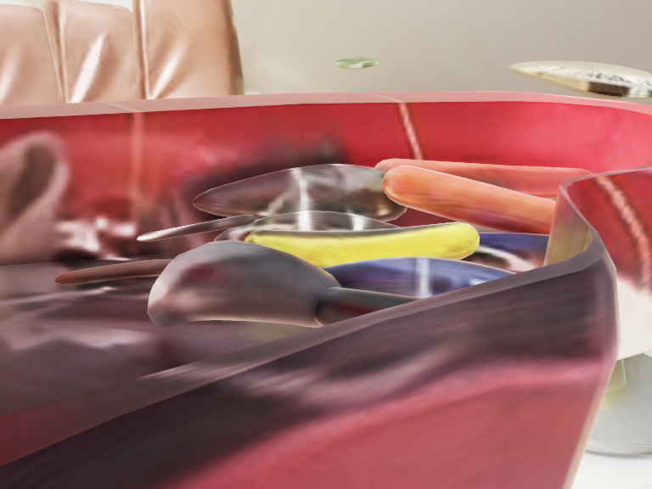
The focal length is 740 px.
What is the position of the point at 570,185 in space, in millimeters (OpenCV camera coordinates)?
(61, -15, 184)

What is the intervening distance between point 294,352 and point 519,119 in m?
0.23

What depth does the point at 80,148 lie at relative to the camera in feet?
0.85

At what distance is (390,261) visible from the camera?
0.670ft

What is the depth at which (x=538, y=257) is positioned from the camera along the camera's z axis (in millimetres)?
243

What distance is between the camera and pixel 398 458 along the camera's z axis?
0.12 m

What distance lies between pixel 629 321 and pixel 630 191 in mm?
48

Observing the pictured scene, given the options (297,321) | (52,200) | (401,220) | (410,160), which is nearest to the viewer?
(297,321)

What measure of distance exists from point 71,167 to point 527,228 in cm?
15.9

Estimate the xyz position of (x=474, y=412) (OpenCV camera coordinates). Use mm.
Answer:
(25, 29, 126)

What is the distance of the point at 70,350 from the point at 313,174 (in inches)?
4.34

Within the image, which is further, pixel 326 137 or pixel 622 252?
pixel 326 137

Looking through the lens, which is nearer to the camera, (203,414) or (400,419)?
(203,414)

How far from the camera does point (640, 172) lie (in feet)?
0.65

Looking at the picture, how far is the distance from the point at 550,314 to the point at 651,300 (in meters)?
0.11

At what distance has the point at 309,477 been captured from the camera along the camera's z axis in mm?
106

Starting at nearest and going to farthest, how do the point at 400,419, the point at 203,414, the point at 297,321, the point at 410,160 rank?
the point at 203,414 → the point at 400,419 → the point at 297,321 → the point at 410,160

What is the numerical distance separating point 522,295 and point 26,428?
82mm

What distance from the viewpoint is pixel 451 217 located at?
25.7 centimetres

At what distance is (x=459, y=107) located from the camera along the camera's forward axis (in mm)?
298

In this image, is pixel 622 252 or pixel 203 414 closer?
pixel 203 414

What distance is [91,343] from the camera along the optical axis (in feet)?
0.67

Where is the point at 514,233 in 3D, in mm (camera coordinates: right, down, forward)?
(64, -4, 251)
